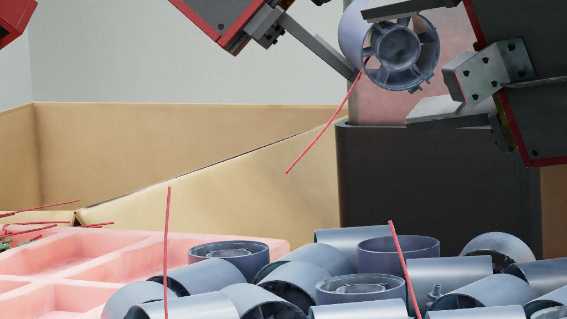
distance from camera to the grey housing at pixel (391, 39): 1.39 m
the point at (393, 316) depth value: 1.21 m
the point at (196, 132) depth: 2.25 m
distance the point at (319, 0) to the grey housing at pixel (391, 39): 0.09 m
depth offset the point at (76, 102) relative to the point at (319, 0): 0.85 m
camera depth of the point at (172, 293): 1.30 m
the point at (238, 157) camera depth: 1.90 m
